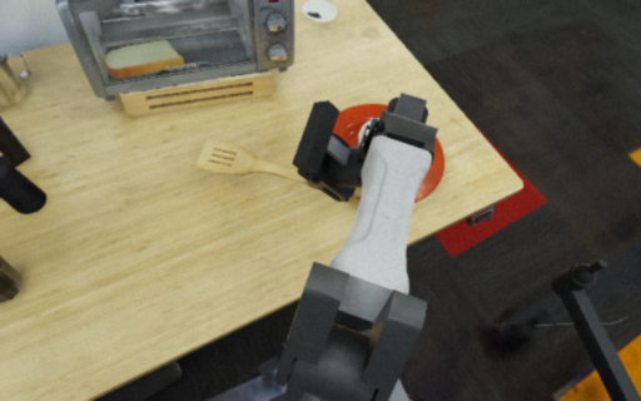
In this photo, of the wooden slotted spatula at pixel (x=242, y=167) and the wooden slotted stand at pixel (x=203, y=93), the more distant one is the wooden slotted stand.
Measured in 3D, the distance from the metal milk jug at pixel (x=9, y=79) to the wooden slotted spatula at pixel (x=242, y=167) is 19 in.
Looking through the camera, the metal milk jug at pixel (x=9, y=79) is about 31 in away.
